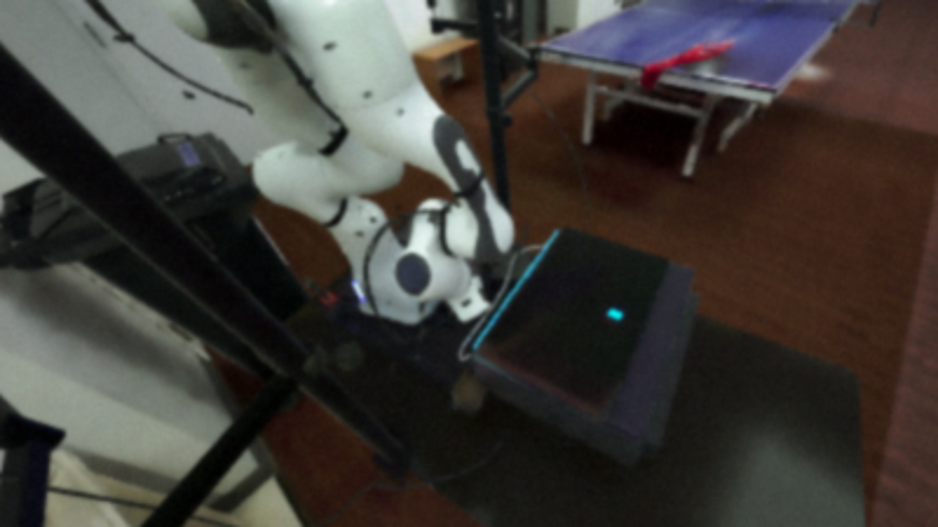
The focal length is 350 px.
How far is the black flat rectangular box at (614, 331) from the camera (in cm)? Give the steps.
True span: about 30.3 cm
Edges: (518, 283), (667, 358)
Span in pixels = sqrt((667 - 518)^2 + (358 - 283)^2) = 167 px
Depth = focal length * true span / span in pixels = 350 * 30.3 / 167 = 63.5 cm
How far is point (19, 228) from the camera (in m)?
0.906
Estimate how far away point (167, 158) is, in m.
1.037
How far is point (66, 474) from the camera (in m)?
0.811
